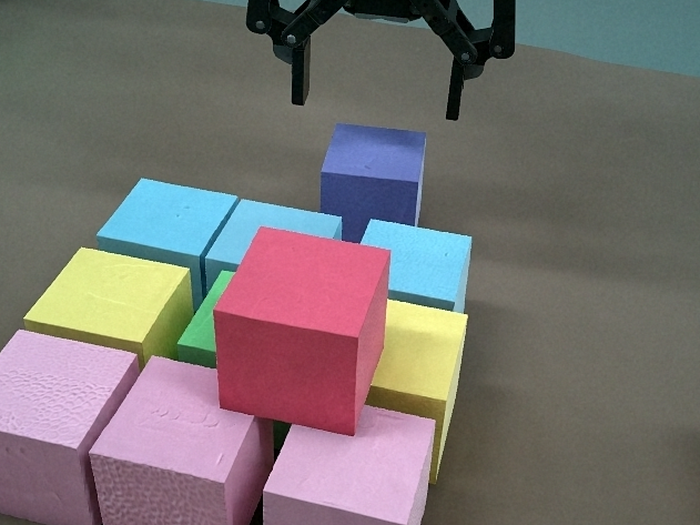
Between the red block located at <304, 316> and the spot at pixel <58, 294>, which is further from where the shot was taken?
the spot at pixel <58, 294>

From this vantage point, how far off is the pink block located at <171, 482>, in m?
~0.416 meters

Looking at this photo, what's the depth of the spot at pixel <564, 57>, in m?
~0.871 meters

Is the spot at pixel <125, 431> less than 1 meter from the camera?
yes

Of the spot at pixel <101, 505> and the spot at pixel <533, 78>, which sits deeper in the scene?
the spot at pixel <533, 78>

